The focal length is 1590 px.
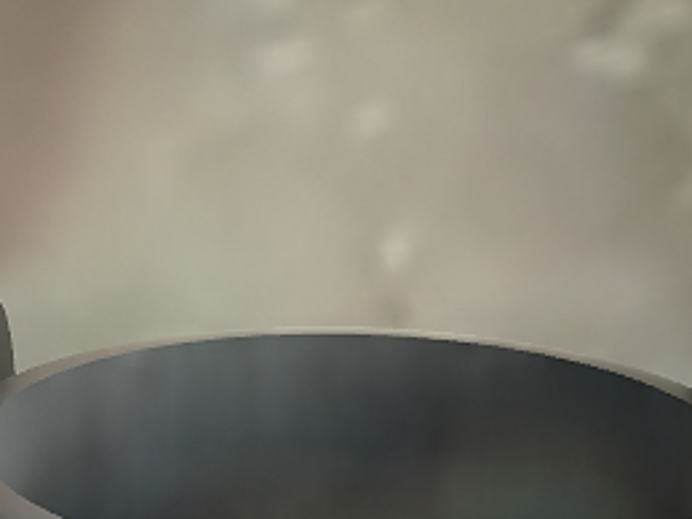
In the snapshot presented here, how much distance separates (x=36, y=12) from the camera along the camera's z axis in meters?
0.132

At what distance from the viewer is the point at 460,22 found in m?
0.134

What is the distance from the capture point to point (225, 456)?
3.03 inches

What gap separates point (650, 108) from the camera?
0.445ft

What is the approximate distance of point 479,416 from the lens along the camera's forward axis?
0.252 feet

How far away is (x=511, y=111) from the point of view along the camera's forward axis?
0.135 metres

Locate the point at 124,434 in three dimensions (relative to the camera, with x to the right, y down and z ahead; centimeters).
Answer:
(-1.0, 0.8, 7.3)

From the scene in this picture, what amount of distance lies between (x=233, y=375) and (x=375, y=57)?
6.2 cm

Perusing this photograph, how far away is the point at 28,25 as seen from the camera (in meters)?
0.132

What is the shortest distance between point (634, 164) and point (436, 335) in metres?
0.064

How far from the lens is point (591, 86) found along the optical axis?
0.443 feet

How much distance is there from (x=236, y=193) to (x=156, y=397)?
0.063 m

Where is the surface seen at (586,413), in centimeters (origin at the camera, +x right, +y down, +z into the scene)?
(1.1, 0.7, 7.3)

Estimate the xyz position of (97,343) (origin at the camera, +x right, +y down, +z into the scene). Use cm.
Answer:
(-2.2, 0.7, 13.8)

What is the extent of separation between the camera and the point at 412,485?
7.8cm
